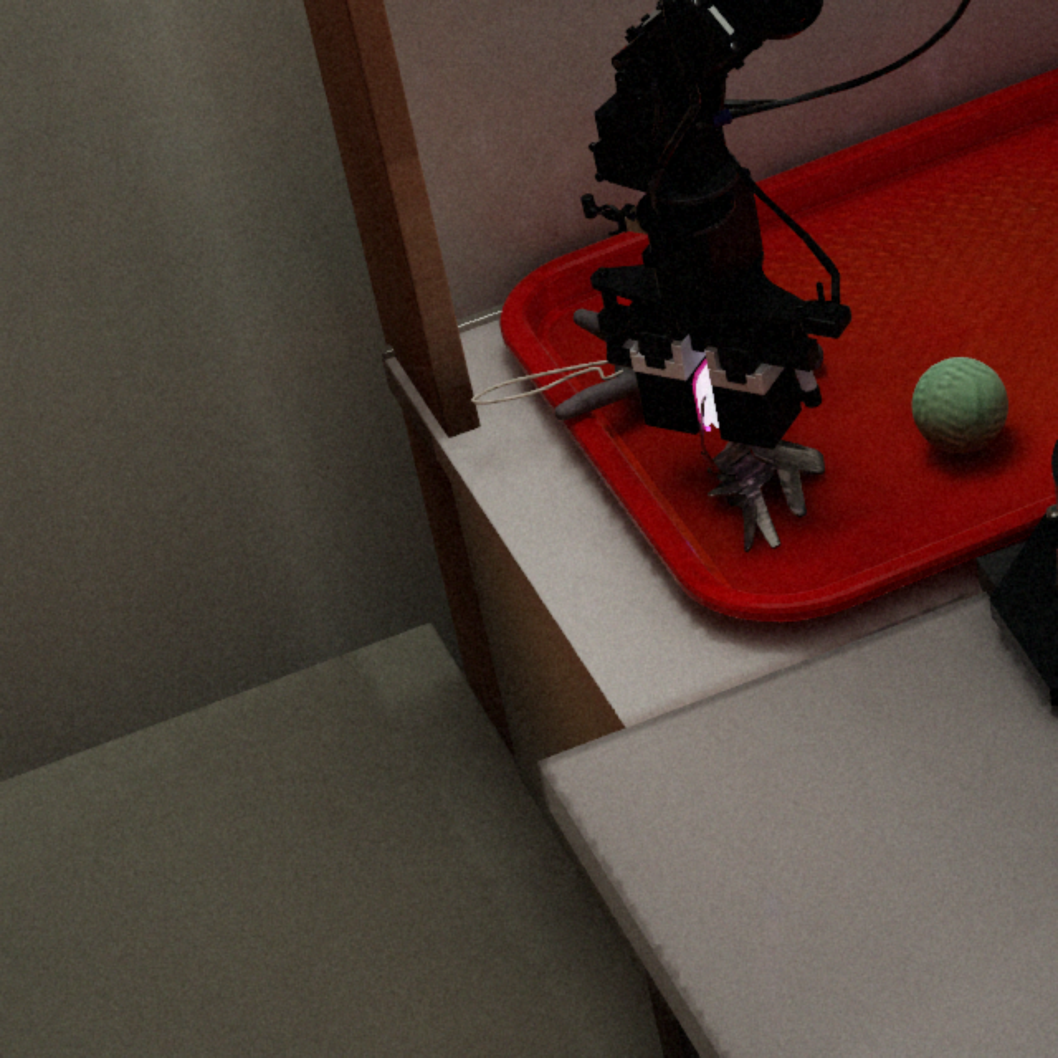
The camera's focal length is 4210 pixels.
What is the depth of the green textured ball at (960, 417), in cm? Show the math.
Real size ≈ 4.1 cm
Edge pixels: (960, 357), (960, 452)
Size in pixels = 452 - 357 = 95 px
Depth = focal length × real size / size in pixels = 4210 × 4.1 / 95 = 181.7 cm
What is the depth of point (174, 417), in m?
2.112
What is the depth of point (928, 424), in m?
1.796
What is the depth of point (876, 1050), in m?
1.531
